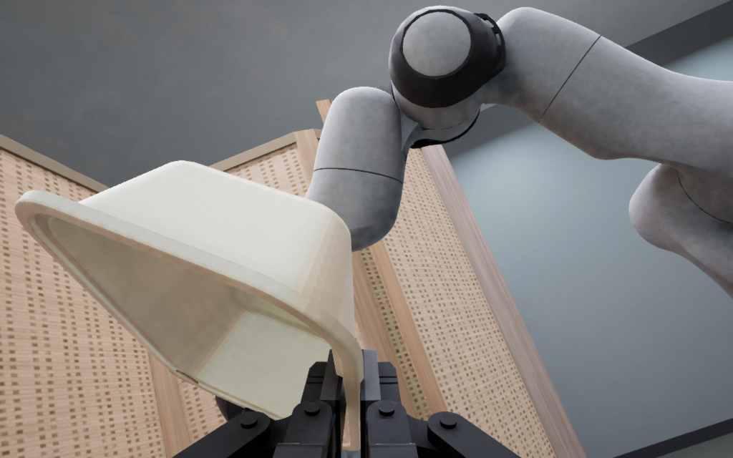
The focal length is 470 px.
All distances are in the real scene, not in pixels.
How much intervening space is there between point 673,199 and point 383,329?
703 millimetres

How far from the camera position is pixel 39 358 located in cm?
82.4

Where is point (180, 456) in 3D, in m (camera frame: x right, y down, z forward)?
(-0.049, 0.061, 0.124)

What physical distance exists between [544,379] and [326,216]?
4.181 feet

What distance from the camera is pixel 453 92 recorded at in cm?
47.0

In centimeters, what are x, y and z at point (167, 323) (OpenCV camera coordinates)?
(-10.6, 5.0, 24.8)

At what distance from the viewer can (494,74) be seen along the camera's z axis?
0.48 m

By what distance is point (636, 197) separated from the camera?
0.57 meters

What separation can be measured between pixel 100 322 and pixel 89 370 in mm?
115

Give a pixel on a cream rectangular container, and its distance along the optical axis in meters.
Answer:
(230, 315), 0.290 meters

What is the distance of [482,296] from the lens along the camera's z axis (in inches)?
52.76

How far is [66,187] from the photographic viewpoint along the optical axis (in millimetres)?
1069

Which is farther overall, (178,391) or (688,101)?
(178,391)

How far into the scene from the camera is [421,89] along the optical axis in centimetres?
46.9

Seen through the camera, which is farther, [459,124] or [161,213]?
[459,124]

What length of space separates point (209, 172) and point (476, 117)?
497 mm

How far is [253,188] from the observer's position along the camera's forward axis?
0.17 m

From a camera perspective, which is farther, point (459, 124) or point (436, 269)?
point (436, 269)
